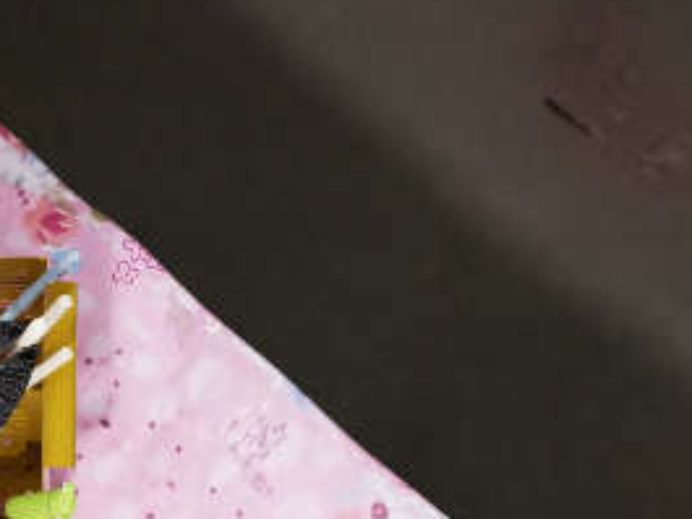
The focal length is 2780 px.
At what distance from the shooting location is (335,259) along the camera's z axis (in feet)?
7.98

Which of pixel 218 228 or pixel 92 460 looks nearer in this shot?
pixel 92 460

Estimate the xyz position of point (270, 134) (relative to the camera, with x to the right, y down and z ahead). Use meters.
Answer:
(-0.067, -0.111, 2.461)

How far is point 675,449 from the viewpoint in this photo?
2.41 metres

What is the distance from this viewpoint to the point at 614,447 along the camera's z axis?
240.5cm

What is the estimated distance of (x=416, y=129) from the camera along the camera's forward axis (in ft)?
8.12

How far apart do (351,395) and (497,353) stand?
0.13 metres

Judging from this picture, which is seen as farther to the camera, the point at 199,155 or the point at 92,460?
the point at 199,155

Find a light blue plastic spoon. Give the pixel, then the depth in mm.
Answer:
(56, 275), 1485 mm

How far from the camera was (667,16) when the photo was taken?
2525 millimetres

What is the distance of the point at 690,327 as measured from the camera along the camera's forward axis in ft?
8.01

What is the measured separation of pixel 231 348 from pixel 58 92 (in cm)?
86.1

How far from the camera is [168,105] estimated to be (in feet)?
8.07

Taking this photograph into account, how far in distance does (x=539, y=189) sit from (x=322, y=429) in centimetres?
87.2

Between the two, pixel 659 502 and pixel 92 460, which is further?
pixel 659 502

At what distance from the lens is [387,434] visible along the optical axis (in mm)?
2391

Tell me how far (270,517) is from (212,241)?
2.740 ft

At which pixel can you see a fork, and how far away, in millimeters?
(27, 504), 1463 millimeters

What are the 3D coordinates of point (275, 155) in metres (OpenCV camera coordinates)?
(-0.062, -0.092, 2.456)
